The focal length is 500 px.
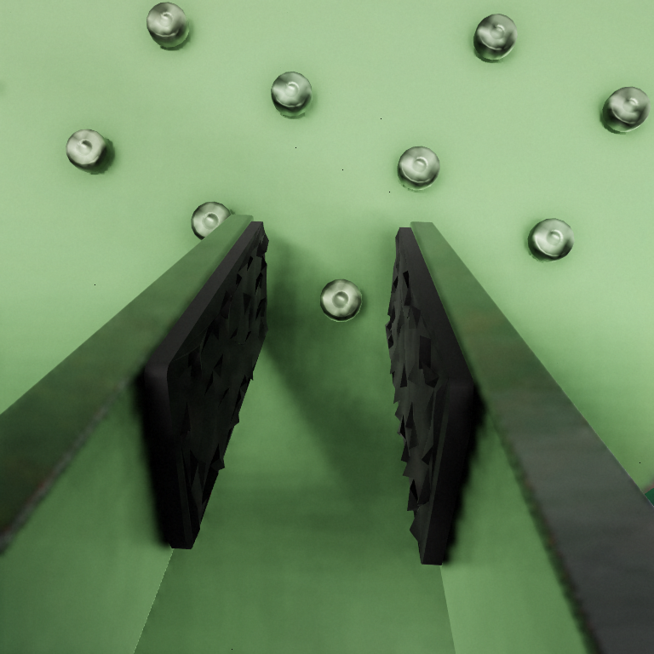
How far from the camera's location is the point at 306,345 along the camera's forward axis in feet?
0.345

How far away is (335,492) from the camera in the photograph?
0.338 feet

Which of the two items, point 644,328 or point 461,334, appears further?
point 644,328

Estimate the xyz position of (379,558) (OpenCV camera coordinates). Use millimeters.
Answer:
(11, 47, 102)

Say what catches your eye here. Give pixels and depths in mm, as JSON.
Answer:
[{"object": "small round metallic knob", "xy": [341, 292], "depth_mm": 102}]

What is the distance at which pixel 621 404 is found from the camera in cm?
10.3

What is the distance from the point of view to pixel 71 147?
105mm

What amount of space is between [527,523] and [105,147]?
10.8cm

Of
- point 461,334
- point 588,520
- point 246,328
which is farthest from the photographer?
point 246,328

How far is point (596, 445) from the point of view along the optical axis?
33mm

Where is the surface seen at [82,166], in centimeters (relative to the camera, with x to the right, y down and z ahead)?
(-5.1, -3.4, 10.5)

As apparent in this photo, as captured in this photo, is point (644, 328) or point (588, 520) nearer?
point (588, 520)

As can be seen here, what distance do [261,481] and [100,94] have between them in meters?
0.091

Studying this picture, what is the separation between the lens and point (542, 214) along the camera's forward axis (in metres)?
0.105

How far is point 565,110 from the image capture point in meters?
0.107

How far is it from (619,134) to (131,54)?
107 mm

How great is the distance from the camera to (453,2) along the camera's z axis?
10.9 centimetres

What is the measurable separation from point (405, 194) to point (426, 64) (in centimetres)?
2.9
